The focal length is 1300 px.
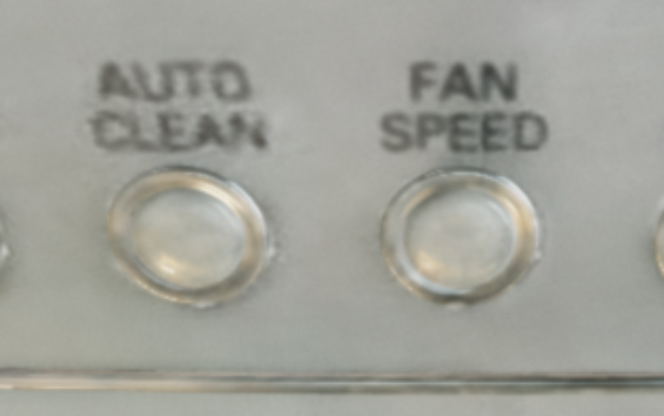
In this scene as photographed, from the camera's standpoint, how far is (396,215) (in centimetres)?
11.9

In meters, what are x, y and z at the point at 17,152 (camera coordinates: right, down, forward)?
(-0.028, -0.005, 0.119)

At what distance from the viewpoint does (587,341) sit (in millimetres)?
126

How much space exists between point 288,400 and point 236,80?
1.46 inches

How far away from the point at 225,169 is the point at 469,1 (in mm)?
27

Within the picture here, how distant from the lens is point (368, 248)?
121 millimetres

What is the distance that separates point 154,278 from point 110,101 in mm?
19

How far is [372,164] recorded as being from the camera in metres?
0.116

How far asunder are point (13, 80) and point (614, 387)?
0.064 metres

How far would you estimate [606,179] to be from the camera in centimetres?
11.6

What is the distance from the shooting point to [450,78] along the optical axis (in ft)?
0.364

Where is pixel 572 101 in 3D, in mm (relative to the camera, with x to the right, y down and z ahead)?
(21, -9, 111)

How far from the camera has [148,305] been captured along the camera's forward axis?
127mm

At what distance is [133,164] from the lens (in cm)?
11.8

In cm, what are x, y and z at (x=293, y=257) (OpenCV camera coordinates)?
(-0.4, 0.5, 12.3)

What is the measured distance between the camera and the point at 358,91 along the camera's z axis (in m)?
0.112
